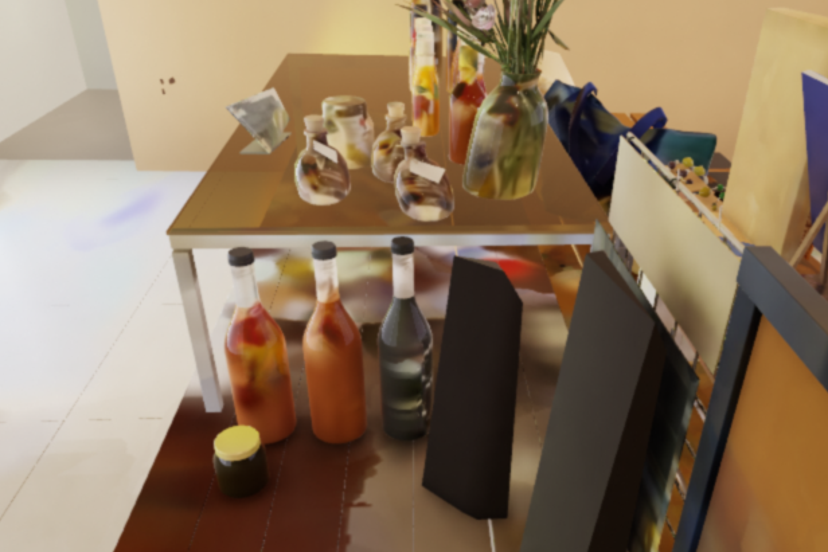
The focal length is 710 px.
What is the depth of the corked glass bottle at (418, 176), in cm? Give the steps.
Physical span ≈ 13.9 cm
Opposite edges: (402, 127), (433, 221)
Apparent span = √((433 - 402)² + (221 - 127)²) = 99 px
Depth = focal length · physical span / apparent span = 710 · 13.9 / 99 = 99.7 cm
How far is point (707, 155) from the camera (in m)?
1.26
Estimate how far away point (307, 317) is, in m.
1.35
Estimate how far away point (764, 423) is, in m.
0.50
